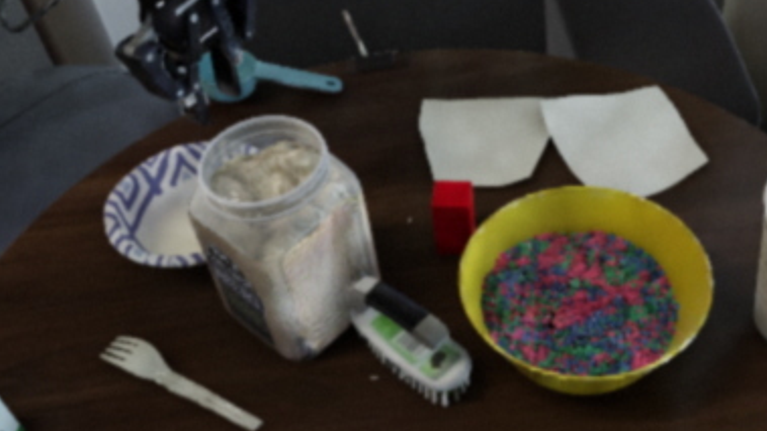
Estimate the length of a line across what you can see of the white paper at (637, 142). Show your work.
Physical span: about 12.1 cm
Endpoints: (558, 151), (691, 136)
Span in pixels = sqrt((691 - 558)^2 + (151 - 136)^2) = 134 px
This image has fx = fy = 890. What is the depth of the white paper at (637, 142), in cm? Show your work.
Depth = focal length * physical span / span in pixels = 890 * 12.1 / 134 = 80.4 cm
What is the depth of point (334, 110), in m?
0.875
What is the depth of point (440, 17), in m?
1.777
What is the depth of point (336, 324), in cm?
67.3
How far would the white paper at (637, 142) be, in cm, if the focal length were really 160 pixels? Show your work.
Depth = focal length * physical span / span in pixels = 160 * 12.1 / 134 = 14.4 cm
